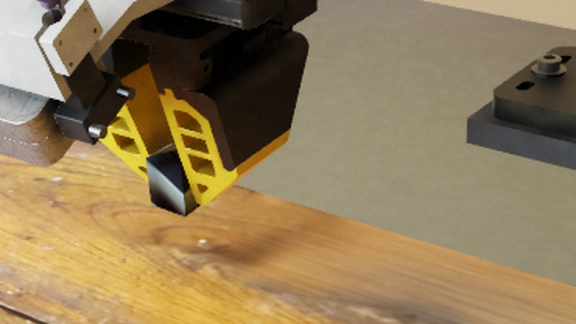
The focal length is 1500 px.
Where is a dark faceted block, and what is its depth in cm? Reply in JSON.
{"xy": [178, 190], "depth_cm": 55.9}
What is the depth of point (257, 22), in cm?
48.5
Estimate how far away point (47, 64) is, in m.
0.454
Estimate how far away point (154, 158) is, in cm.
55.7
